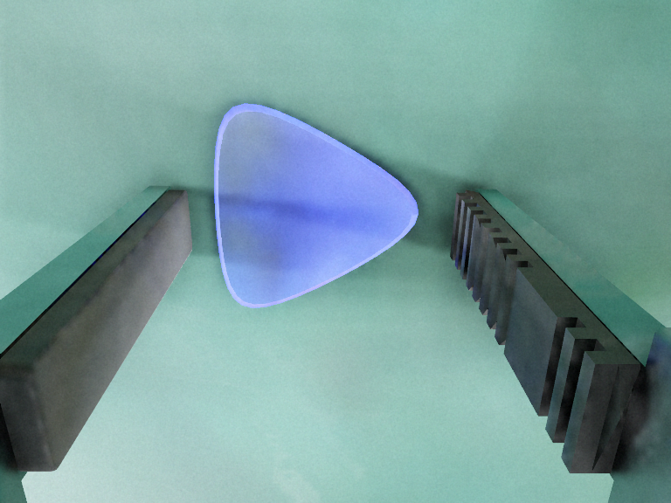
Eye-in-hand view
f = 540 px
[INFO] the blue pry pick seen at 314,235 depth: 0.10 metres.
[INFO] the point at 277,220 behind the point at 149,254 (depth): 0.02 metres.
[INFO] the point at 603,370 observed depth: 0.05 metres.
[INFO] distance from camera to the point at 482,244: 0.08 metres.
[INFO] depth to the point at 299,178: 0.09 metres.
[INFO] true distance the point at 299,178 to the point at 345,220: 0.01 metres.
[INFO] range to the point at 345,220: 0.09 metres.
